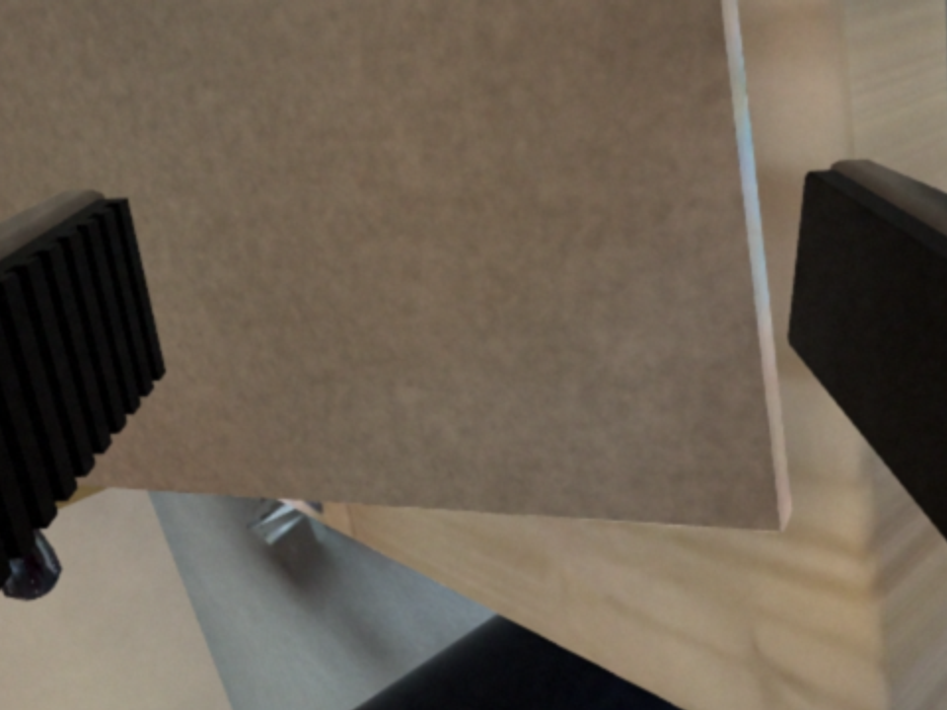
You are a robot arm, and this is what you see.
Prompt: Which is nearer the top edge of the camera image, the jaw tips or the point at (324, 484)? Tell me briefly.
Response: The jaw tips are closer to the top edge than the point at (324, 484).

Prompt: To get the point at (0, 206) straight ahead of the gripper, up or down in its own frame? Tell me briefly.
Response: Move down.

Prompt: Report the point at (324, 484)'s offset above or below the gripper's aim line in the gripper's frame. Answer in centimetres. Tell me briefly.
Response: Move 6.7 cm down.

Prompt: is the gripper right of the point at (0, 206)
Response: Yes

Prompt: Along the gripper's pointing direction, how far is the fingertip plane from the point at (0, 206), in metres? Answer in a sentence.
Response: The point at (0, 206) lies ahead of the gripper tips, along the gripper axis, by 0.094 m.

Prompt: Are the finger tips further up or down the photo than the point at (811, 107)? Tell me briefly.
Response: In the photo, the finger tips appear further down.

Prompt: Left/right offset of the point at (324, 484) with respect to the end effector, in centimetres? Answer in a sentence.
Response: The left-right offset of the point at (324, 484) with respect to the end effector is 3.3 cm left.

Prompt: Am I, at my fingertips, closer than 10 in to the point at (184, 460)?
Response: Yes

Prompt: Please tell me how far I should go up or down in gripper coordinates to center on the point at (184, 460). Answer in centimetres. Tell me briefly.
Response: It's 7.2 cm down.

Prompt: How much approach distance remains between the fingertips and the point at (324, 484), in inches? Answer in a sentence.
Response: In the gripper's forward direction, the gap from the tips to the point at (324, 484) measures 2.2 in.

